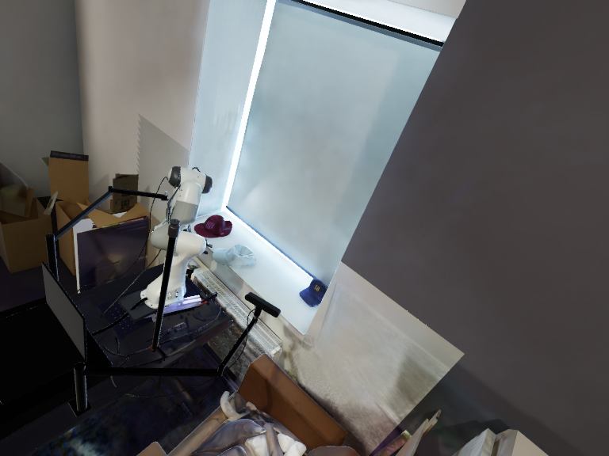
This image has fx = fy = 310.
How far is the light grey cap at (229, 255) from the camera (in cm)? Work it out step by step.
Physical size: about 27.6 cm
Opposite edges: (213, 257), (255, 254)
Apparent size = sqrt((255 - 213)^2 + (257 - 254)^2) = 42 px
Distance from the camera = focal length * physical size / apparent size = 310 * 27.6 / 42 = 203.7 cm
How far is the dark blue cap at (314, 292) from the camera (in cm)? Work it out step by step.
Physical size: about 16.8 cm
Opposite edges: (305, 303), (323, 284)
Apparent size = sqrt((323 - 305)^2 + (303 - 284)^2) = 26 px
Distance from the camera = focal length * physical size / apparent size = 310 * 16.8 / 26 = 200.3 cm
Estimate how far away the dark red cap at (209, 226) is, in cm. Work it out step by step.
Physical size: about 27.2 cm
Opposite edges: (194, 226), (232, 226)
Apparent size = 232 - 194 = 38 px
Distance from the camera = focal length * physical size / apparent size = 310 * 27.2 / 38 = 221.9 cm
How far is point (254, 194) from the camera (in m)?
2.315
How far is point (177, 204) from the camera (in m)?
1.473
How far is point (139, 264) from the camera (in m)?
2.483
